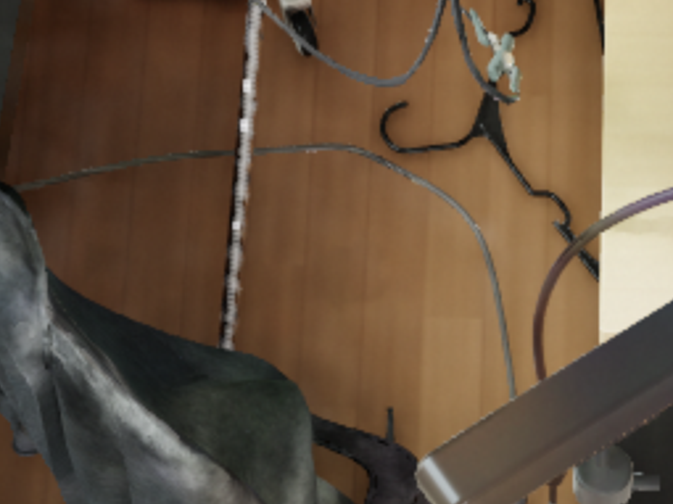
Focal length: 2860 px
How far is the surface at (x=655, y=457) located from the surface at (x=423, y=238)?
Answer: 1 foot
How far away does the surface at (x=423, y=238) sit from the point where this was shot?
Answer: 9 feet
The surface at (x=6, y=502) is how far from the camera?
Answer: 9 feet
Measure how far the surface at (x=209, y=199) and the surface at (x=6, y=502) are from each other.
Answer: 1 foot
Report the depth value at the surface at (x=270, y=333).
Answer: 9 feet
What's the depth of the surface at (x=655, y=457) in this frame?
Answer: 8 feet
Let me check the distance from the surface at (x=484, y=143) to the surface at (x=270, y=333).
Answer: 1 foot
